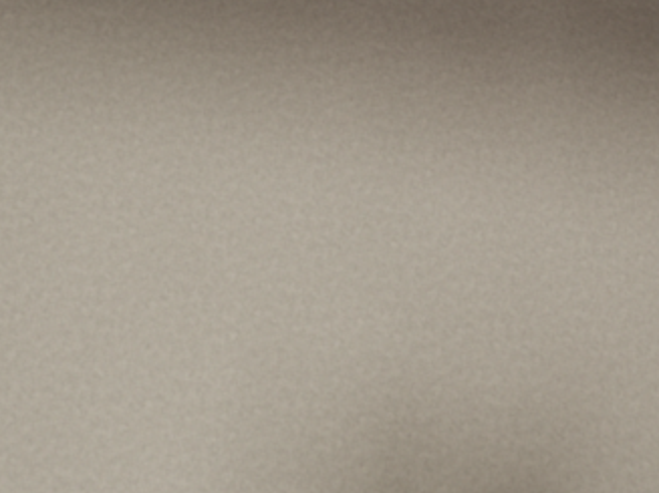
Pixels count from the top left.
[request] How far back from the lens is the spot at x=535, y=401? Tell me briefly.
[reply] Around 88.9 cm.
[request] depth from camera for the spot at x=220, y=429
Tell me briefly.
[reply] 83.2 cm, roughly.
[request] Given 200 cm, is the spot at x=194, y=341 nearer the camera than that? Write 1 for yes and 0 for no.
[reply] 1
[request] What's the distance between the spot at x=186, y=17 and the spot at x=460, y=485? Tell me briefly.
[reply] 36.0 cm or so.
